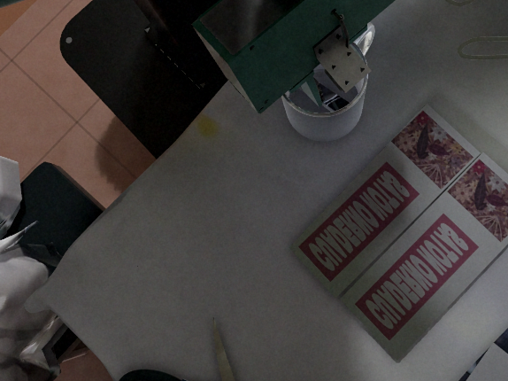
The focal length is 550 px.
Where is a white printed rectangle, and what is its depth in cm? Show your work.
Position in the image: (500, 207)
Edges: (410, 226), (470, 283)
Size in pixels = sqrt((470 - 410)**2 + (283 - 226)**2) = 83 px
Physical size ~ 7.8 cm
Depth = focal length * physical size / size in pixels = 550 * 7.8 / 83 = 51.7 cm
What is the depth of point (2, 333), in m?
0.78
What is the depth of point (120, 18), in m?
1.07
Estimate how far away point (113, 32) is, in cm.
106.4
